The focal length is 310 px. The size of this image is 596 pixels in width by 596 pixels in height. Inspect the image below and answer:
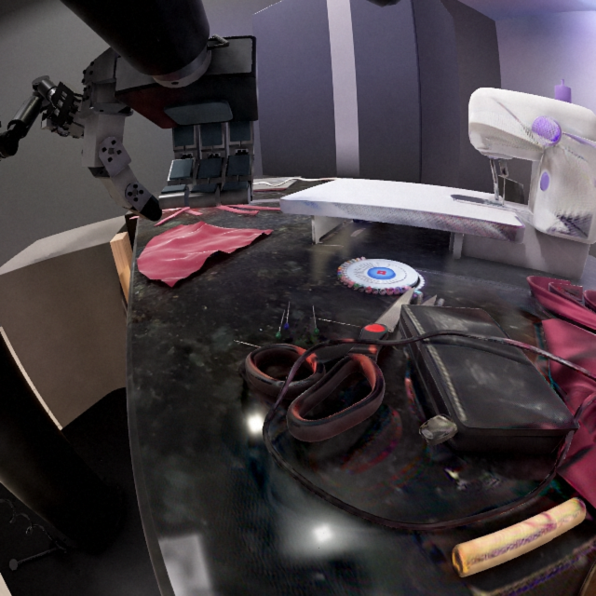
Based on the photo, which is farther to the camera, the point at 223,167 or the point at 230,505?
the point at 223,167

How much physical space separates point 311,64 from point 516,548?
1.46 metres

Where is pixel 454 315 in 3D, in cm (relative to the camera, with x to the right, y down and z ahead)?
(10.1, 1.1, 17.9)

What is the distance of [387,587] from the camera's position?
0.07m

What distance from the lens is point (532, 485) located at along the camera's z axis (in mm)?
90

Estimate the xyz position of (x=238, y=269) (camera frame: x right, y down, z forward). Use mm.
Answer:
(-64, -31, 328)

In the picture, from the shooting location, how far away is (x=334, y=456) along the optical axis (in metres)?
0.12

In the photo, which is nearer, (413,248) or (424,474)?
(424,474)

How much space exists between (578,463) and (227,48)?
11.71 inches

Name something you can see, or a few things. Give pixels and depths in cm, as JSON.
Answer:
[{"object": "thin dark cable", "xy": [538, 350], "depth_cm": 12.2}, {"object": "white pin wheel", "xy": [354, 272], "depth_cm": 29.2}, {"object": "white sewing machine table", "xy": [340, 203], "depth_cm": 30.2}, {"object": "pink fan shaped fabric", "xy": [174, 264], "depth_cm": 34.4}, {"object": "small cream cylinder", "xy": [548, 529], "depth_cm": 6.2}, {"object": "black zip pouch", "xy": [494, 415], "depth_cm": 10.7}]

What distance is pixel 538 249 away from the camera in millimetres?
277

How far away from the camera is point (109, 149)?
0.607 ft

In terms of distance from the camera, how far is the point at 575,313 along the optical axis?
0.589 feet

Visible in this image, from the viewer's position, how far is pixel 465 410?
0.11m

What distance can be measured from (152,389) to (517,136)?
1.296 feet

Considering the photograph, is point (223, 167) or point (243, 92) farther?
point (223, 167)

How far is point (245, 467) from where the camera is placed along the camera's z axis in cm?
12.1

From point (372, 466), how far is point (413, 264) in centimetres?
24.4
